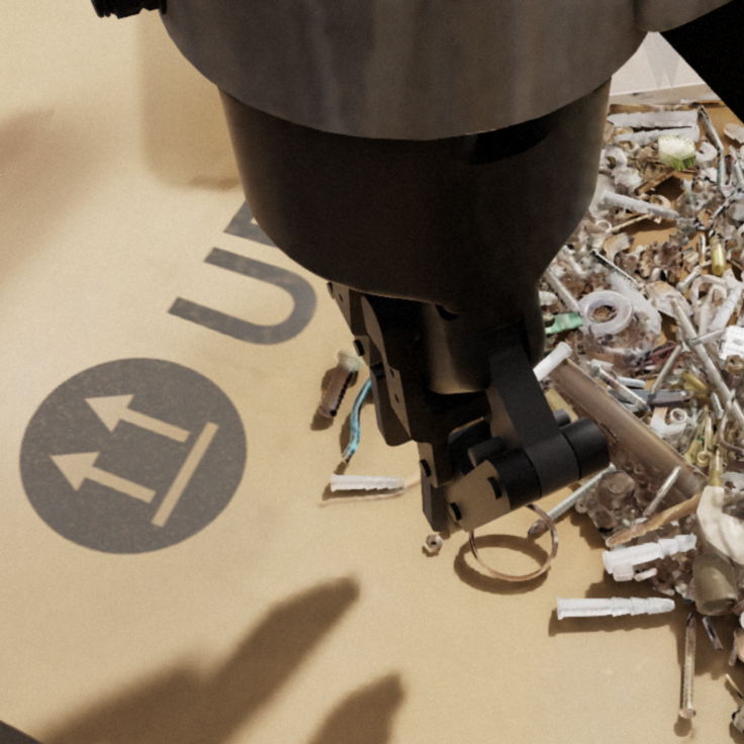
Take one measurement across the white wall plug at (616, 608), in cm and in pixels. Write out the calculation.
Actual size ≈ 3.9 cm
Endpoints: (557, 608), (674, 608)
Size in the image = 674 - 557 = 117 px
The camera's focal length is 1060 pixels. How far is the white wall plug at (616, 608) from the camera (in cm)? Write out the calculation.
Distance = focal length × actual size / size in the image = 1060 × 3.9 / 117 = 35.3 cm
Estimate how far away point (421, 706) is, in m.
0.33
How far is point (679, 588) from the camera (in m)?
0.35
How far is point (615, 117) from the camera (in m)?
0.48
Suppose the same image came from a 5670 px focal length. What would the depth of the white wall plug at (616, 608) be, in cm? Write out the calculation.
Distance = focal length × actual size / size in the image = 5670 × 3.9 / 117 = 189.0 cm
